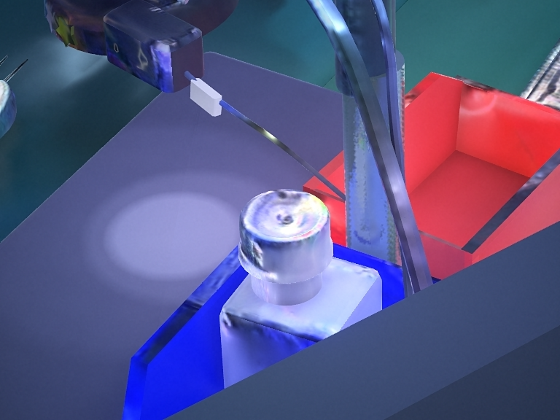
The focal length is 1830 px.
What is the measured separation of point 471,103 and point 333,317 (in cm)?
25.1

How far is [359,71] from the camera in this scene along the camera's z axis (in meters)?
0.766

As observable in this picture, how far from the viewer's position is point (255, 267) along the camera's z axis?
86.8cm

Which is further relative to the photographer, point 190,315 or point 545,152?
point 545,152

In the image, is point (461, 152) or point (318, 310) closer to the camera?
point (318, 310)

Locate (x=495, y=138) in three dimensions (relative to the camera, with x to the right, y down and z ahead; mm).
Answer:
(127, -42, 1082)

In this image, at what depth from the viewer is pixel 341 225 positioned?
3.175 ft

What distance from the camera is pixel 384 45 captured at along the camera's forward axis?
30.48 inches

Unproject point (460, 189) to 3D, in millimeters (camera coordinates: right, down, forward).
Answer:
(106, -12, 1073)

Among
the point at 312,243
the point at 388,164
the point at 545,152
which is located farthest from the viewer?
the point at 545,152

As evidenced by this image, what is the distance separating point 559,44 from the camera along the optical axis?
45.56 inches

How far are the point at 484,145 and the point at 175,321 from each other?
0.288m

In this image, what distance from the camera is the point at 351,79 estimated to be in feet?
2.515

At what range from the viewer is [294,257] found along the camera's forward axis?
0.857 metres

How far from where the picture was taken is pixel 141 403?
856mm

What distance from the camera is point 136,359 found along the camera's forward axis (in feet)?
2.811

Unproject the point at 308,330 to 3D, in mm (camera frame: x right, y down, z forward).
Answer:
(13, 57, 866)

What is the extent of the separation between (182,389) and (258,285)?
0.205 ft

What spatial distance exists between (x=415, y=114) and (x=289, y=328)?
21.6 cm

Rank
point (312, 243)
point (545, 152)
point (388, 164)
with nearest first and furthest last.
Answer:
point (388, 164)
point (312, 243)
point (545, 152)

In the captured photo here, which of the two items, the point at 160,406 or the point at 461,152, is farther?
the point at 461,152

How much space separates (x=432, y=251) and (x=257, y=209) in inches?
4.33

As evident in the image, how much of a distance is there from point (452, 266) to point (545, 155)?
6.27 inches
